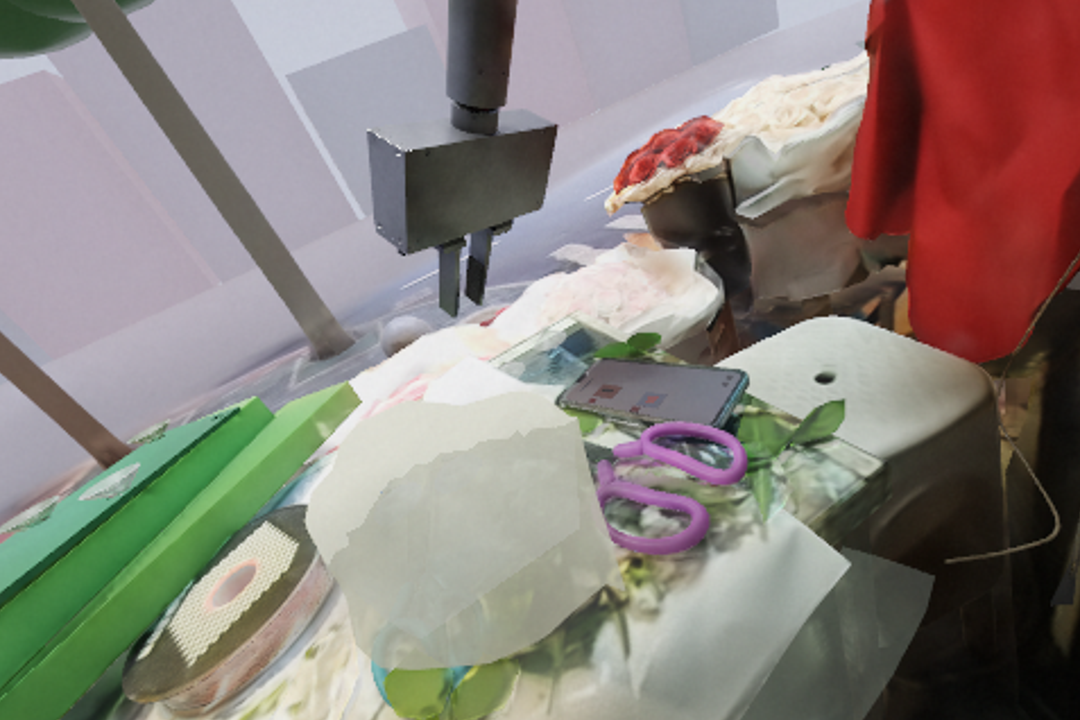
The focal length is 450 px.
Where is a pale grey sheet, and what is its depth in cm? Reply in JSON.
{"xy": [487, 472], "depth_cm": 29.3}
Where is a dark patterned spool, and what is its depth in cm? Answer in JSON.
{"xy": [173, 662], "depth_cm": 30.3}
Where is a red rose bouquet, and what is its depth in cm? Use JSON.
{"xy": [680, 195], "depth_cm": 86.5}
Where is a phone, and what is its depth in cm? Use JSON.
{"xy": [653, 388], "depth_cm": 38.6}
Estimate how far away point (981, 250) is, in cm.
54.8
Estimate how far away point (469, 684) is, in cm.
23.2
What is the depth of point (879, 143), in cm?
60.7
